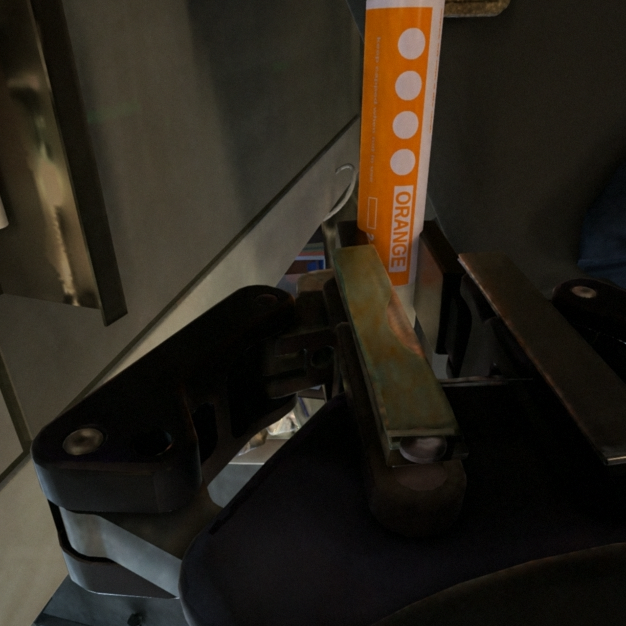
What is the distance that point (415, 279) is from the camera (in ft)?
0.532

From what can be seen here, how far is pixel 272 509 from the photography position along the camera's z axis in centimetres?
7.7

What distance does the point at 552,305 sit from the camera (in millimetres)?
100

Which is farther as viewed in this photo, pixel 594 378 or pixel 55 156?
pixel 55 156

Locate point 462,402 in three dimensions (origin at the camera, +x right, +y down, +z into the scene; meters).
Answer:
(0.024, 0.014, 0.096)

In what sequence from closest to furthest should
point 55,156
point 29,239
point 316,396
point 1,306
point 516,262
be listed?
point 55,156
point 29,239
point 1,306
point 516,262
point 316,396

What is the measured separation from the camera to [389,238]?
153mm

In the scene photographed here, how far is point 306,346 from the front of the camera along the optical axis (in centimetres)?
12.2

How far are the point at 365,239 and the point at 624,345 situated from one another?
64 millimetres

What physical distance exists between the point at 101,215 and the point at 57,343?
0.425 ft

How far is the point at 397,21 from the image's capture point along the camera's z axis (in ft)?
0.423

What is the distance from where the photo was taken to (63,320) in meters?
0.356

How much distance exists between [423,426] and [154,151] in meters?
0.403

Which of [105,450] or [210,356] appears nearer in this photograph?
[105,450]

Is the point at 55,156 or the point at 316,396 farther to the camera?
the point at 316,396

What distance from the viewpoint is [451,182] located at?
342 mm

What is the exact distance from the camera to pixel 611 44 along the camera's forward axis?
0.967 feet

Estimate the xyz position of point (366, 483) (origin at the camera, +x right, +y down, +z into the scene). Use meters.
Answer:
(0.007, 0.022, 0.077)

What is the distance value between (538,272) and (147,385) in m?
0.310

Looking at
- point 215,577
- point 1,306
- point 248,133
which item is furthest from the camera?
point 248,133

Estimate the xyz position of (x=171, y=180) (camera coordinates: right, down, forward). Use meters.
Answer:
(-0.111, -0.103, 0.460)

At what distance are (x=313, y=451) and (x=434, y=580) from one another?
0.085ft

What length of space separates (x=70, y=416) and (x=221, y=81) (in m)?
0.492
